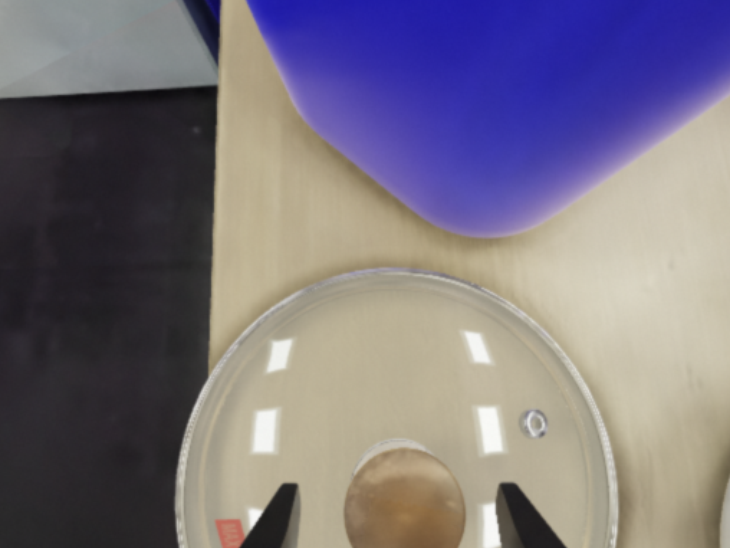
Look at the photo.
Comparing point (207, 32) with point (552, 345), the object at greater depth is point (207, 32).
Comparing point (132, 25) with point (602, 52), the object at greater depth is point (132, 25).
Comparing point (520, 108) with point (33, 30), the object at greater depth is point (33, 30).
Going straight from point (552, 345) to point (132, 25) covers 99 cm.
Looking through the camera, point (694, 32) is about 7 cm away.
